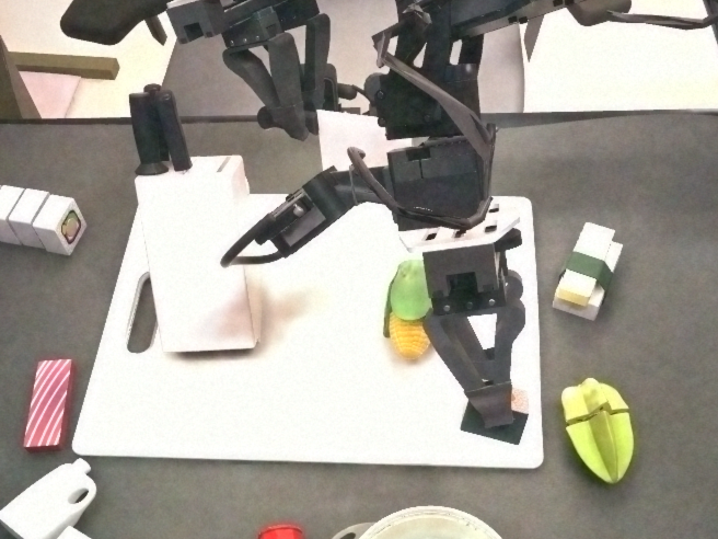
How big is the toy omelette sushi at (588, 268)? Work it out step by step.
Real span ≈ 7.9 cm
Opposite edges: (573, 314), (603, 226)
Span in pixels = √((603 − 573)² + (314 − 226)²) = 93 px
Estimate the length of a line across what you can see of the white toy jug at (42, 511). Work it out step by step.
Real span ≈ 7.0 cm
Opposite edges: (16, 538), (90, 466)
Span in pixels = √((90 − 16)² + (538 − 466)²) = 103 px
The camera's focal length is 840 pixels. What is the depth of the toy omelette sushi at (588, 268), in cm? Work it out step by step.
Distance = focal length × real span ÷ span in pixels = 840 × 7.9 ÷ 93 = 71.4 cm
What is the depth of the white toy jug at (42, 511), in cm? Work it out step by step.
Distance = focal length × real span ÷ span in pixels = 840 × 7.0 ÷ 103 = 57.1 cm
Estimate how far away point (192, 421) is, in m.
0.646
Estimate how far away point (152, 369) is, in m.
0.670
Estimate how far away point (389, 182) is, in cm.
45.2
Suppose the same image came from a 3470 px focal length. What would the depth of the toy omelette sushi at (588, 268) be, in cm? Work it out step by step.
Distance = focal length × real span ÷ span in pixels = 3470 × 7.9 ÷ 93 = 294.8 cm
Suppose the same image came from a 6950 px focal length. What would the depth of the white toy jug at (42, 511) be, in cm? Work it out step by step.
Distance = focal length × real span ÷ span in pixels = 6950 × 7.0 ÷ 103 = 472.3 cm
